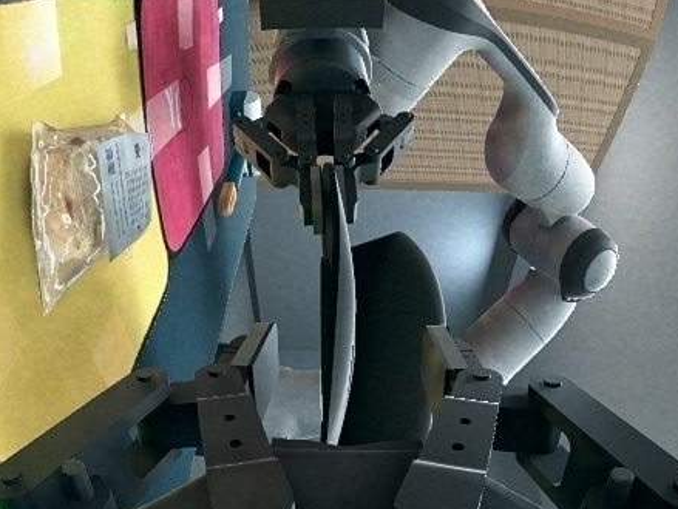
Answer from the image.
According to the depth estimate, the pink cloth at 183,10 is 0.416 meters from the camera.
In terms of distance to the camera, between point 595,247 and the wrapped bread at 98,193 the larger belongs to point 595,247.
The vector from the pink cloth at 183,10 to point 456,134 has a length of 0.817 meters.
